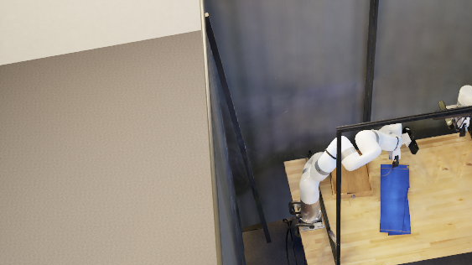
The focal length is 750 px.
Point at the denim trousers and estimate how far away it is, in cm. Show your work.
Position in the image: (398, 207)
Opposite edges: (380, 200), (408, 200)
Apparent size = 408 - 380 = 28 px
Real size ≈ 14.8 cm
Distance from the camera = focal length · real size / apparent size = 750 · 14.8 / 28 = 396.4 cm
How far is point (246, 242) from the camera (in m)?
4.911
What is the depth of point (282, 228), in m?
4.958
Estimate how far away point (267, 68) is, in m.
3.906
